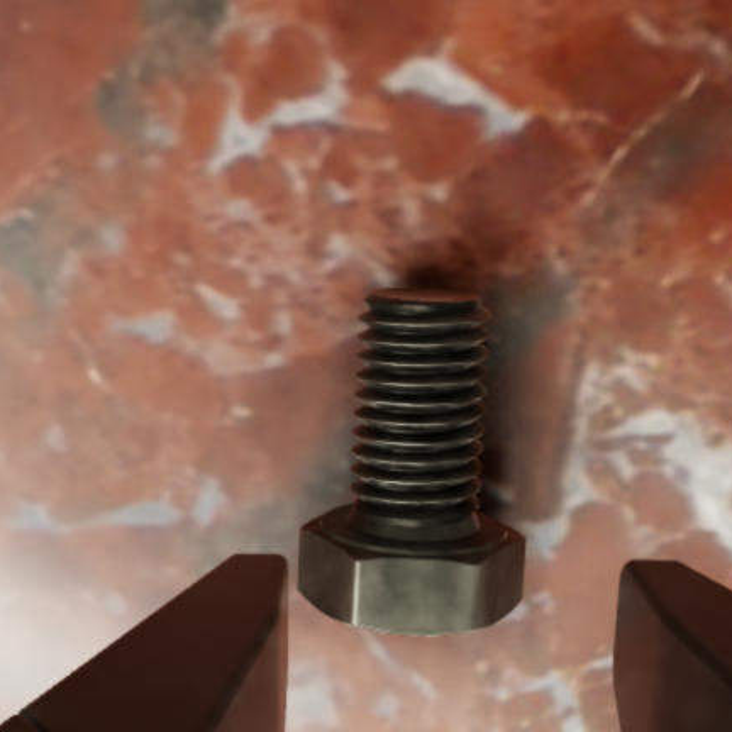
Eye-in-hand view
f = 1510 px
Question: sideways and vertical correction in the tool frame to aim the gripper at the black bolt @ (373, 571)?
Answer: 0.5 cm to the left; 1.2 cm down

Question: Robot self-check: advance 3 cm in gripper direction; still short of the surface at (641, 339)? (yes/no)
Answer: Yes

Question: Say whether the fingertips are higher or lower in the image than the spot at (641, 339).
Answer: Lower

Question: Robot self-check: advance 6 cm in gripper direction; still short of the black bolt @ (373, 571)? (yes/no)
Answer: No

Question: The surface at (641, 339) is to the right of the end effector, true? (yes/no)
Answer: Yes

